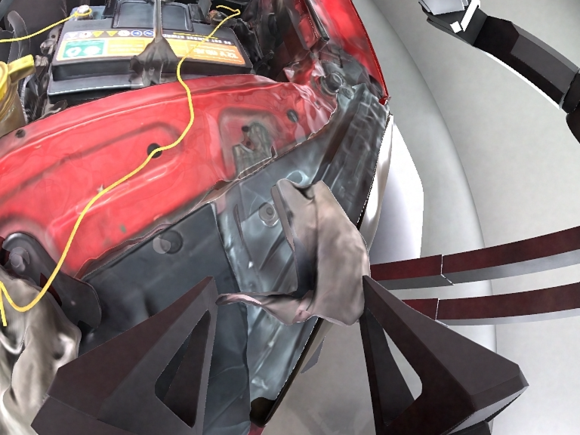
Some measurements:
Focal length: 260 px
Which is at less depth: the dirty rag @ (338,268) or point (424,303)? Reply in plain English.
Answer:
Between point (424,303) and the dirty rag @ (338,268), the nearer to the camera turns out to be the dirty rag @ (338,268).
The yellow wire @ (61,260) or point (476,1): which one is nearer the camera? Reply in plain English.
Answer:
Looking at the yellow wire @ (61,260) and point (476,1), the camera sits closer to the yellow wire @ (61,260).
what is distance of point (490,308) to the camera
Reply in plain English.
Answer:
From the viewpoint of this photo, point (490,308) is 0.329 m away.
